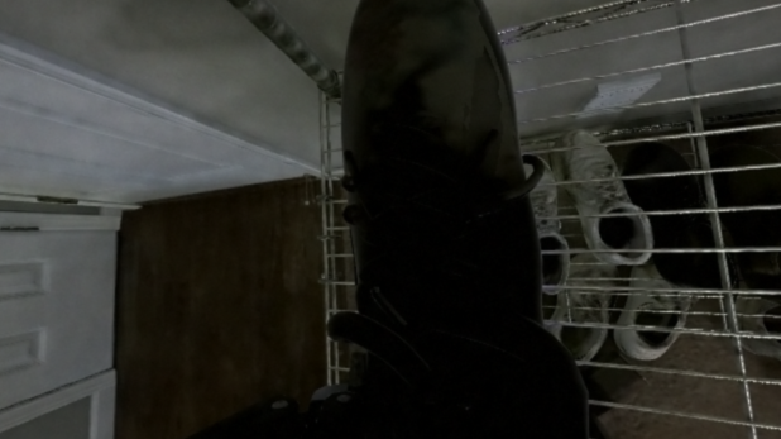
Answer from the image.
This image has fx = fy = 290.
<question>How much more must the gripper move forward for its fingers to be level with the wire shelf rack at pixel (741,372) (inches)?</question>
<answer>3.1 inches.</answer>
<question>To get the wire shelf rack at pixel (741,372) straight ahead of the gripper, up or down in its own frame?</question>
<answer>Down.</answer>
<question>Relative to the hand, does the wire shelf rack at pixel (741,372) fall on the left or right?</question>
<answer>Right.</answer>
